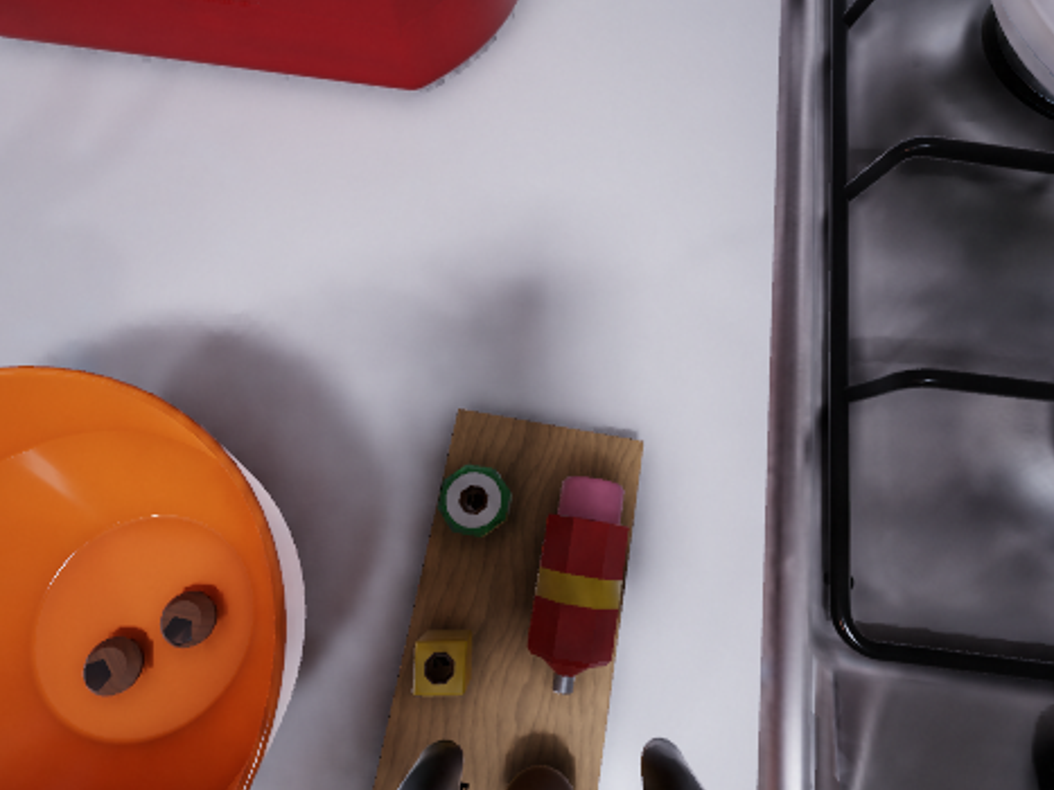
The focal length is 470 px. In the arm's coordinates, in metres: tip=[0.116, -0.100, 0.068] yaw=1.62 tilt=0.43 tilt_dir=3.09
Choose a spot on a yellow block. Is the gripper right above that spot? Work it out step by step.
Yellow block: pixel (452, 644)
Spot straight below the gripper: (547, 680)
Gap right in the image ≈ -0.031 m
Gap up in the image ≈ 0.017 m
Image right, in the arm's axes = (cos(yaw), sin(yaw)) = (cos(1.62), sin(1.62)) = (-0.049, 0.999)
Image up, in the arm's axes = (-sin(yaw), cos(yaw)) = (-0.999, -0.049)
Move = gap right × image right + gap up × image up = -0.031 × (-0.049, 0.999) + 0.017 × (-0.999, -0.049) = (-0.015, -0.032) m
New position = tip + move = (0.116, -0.100) + (-0.015, -0.032) = (0.101, -0.132) m
Length of the move = √((-0.015)² + (-0.032)²) = 0.035 m
Lined up (within 0.02 m)? 0.035 ≥ 0.02, so no
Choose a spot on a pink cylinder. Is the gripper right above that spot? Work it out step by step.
Pink cylinder: pixel (603, 495)
Spot straight below the gripper: (547, 680)
Gap right in the image ≈ 0.018 m
Gap up in the image ≈ 0.064 m
Image right, in the arm's axes = (cos(yaw), sin(yaw)) = (cos(1.62), sin(1.62)) = (-0.049, 0.999)
Image up, in the arm's axes = (-sin(yaw), cos(yaw)) = (-0.999, -0.049)
Move = gap right × image right + gap up × image up = 0.018 × (-0.049, 0.999) + 0.064 × (-0.999, -0.049) = (-0.065, 0.015) m
New position = tip + move = (0.116, -0.100) + (-0.065, 0.015) = (0.051, -0.085) m
Length of the move = √((-0.065)² + 0.015²) = 0.067 m
Lined up (within 0.02 m)? 0.067 ≥ 0.02, so no
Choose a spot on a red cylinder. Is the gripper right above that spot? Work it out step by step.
Red cylinder: pixel (578, 572)
Spot straight below the gripper: (547, 680)
Gap right in the image ≈ 0.010 m
Gap up in the image ≈ 0.040 m
Image right, in the arm's axes = (cos(yaw), sin(yaw)) = (cos(1.62), sin(1.62)) = (-0.049, 0.999)
Image up, in the arm's axes = (-sin(yaw), cos(yaw)) = (-0.999, -0.049)
Move = gap right × image right + gap up × image up = 0.010 × (-0.049, 0.999) + 0.040 × (-0.999, -0.049) = (-0.040, 0.008) m
New position = tip + move = (0.116, -0.100) + (-0.040, 0.008) = (0.076, -0.092) m
Length of the move = √((-0.040)² + 0.008²) = 0.041 m
Lined up (within 0.02 m)? 0.041 ≥ 0.02, so no
